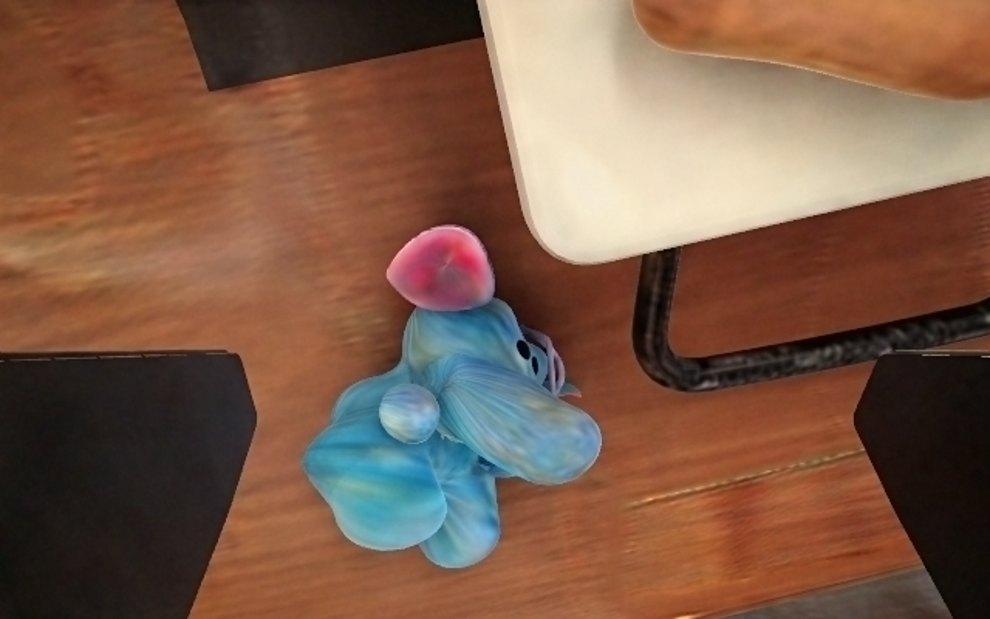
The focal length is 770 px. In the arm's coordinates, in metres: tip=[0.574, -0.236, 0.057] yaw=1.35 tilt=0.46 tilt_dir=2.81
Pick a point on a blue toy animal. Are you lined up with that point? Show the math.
Blue toy animal: at (461, 407)
Going straight down, the gripper lands at: (499, 240)
Error right in the image ≈ -0.011 m
Error up in the image ≈ -0.033 m
Image right, in the arm's axes = (cos(yaw), sin(yaw)) = (cos(1.35), sin(1.35)) = (0.219, 0.976)
Image up, in the arm's axes = (-sin(yaw), cos(yaw)) = (-0.976, 0.219)
Move = error right × image right + error up × image up = -0.011 × (0.219, 0.976) + (-0.033) × (-0.976, 0.219) = (0.030, -0.018) m
Goal = tip + move = (0.574, -0.236) + (0.030, -0.018) = (0.604, -0.254) m
Distance to move = √(0.030² + (-0.018)²) = 0.035 m
Lined up (within 0.02 m)? 0.035 ≥ 0.02, so no
